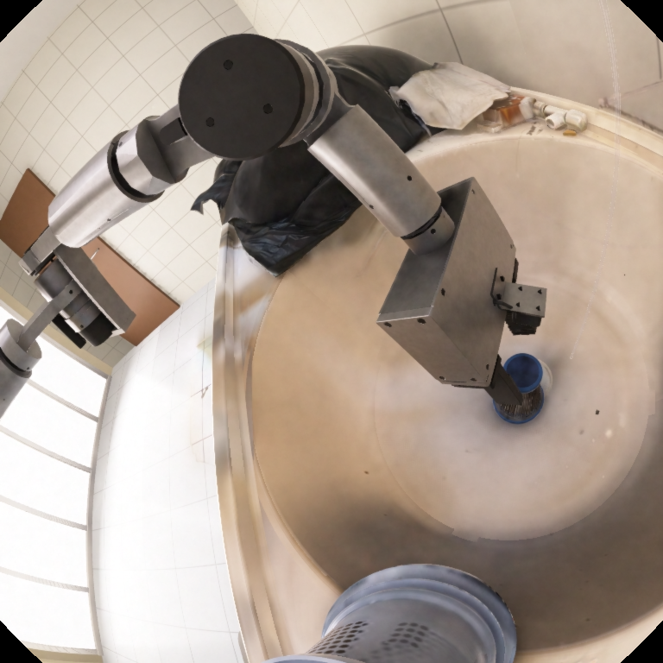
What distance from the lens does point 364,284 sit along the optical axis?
394 millimetres

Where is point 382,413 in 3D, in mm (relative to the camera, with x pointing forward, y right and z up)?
(389, 68, -110)

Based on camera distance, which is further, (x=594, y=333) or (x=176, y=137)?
(x=594, y=333)

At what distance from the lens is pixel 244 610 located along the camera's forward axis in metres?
0.126

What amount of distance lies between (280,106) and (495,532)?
38.1 centimetres

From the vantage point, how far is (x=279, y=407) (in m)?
0.265

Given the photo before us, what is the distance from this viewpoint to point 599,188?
0.224 metres

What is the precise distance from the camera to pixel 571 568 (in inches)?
4.92

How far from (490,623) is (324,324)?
0.324 metres

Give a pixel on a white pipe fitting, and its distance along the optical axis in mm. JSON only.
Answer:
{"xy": [559, 119], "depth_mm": 225}

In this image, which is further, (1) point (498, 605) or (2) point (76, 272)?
(2) point (76, 272)

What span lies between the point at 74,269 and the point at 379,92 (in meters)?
0.408

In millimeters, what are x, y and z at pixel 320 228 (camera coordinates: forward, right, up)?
(332, -12, 118)

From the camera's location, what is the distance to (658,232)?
17.0cm

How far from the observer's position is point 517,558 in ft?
0.589

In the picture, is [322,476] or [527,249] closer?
[322,476]

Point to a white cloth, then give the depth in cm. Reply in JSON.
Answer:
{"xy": [457, 87], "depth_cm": 28.8}

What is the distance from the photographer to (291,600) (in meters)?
0.133

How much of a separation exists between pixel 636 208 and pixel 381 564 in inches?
16.52
